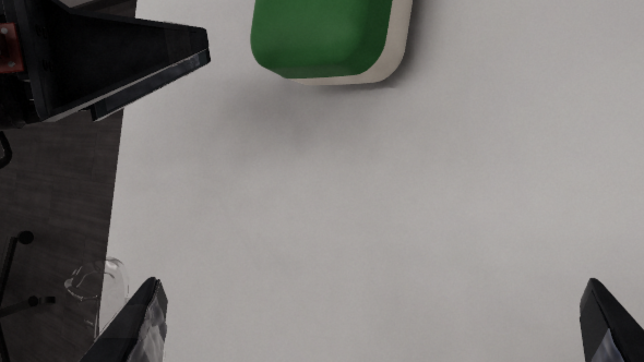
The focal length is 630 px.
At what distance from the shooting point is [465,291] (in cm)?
31.6

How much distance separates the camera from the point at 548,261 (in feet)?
0.94

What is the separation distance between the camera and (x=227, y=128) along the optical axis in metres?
0.49

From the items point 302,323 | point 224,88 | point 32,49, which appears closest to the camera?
point 32,49

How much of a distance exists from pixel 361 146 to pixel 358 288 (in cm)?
8.6

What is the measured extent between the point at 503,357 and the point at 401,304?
0.07m

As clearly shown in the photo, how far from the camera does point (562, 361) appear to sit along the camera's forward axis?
0.27 m

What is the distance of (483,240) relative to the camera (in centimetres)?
31.2

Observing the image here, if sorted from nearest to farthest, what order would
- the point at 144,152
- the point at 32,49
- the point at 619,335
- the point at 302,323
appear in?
the point at 619,335, the point at 32,49, the point at 302,323, the point at 144,152

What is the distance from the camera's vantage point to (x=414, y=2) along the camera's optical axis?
365 mm

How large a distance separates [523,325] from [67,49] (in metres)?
0.25

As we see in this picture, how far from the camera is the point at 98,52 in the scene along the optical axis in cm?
30.4

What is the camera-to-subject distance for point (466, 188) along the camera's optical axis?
1.061 feet

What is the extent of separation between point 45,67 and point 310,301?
20.6 centimetres

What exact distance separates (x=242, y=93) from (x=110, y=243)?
0.759 ft

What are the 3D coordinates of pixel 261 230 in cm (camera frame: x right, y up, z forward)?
(-4.2, -3.5, 44.5)

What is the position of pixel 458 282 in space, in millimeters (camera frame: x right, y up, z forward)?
(71, -53, 320)

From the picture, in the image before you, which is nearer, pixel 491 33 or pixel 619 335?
pixel 619 335

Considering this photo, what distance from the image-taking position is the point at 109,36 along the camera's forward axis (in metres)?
0.30

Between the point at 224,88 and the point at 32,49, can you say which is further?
the point at 224,88

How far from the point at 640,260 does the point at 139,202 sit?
1.449ft

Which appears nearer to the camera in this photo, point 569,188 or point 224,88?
point 569,188

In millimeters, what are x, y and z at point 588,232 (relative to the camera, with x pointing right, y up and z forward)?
(119, -23, 273)
